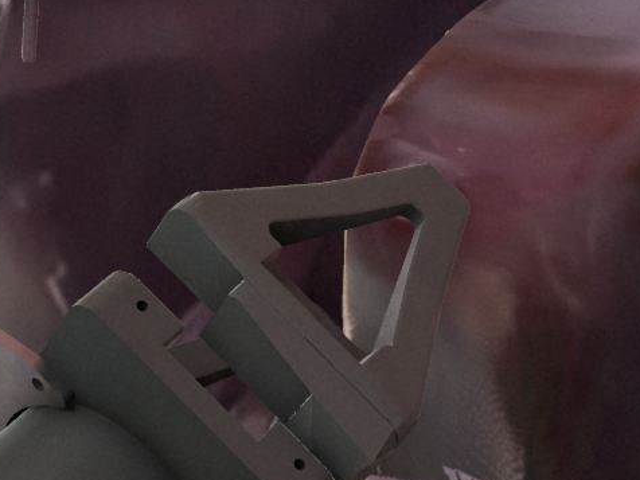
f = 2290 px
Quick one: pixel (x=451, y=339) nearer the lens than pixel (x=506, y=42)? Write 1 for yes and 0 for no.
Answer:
1
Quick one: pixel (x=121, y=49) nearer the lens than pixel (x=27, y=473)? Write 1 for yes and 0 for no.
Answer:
0
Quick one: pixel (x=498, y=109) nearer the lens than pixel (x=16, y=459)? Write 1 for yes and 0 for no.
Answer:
0
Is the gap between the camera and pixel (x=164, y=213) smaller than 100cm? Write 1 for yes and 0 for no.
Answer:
1
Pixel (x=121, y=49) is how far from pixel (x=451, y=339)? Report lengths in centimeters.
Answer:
Approximately 15.0cm.
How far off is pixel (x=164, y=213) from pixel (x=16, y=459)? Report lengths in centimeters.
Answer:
Approximately 23.1cm.
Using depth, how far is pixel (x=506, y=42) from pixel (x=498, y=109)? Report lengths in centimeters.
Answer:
Approximately 5.9cm.
